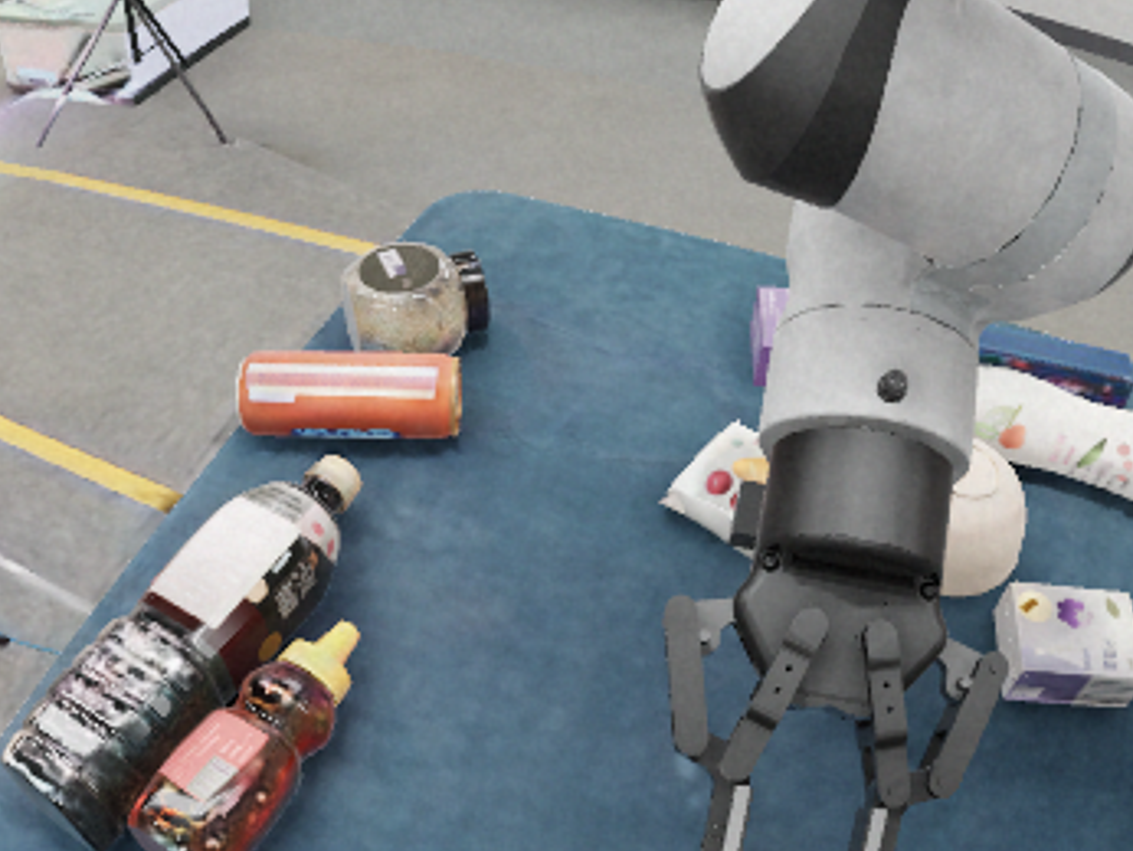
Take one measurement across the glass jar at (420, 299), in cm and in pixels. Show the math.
True span ≈ 8.4 cm
Opposite edges: (343, 299), (464, 299)
Span in pixels = 464 - 343 = 121 px
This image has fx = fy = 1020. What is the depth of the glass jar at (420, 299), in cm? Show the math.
Distance = focal length * true span / span in pixels = 1020 * 8.4 / 121 = 70.8 cm
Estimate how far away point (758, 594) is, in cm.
37.0
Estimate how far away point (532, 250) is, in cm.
84.5
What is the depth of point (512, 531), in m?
0.627
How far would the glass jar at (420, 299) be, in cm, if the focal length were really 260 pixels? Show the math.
Distance = focal length * true span / span in pixels = 260 * 8.4 / 121 = 18.0 cm
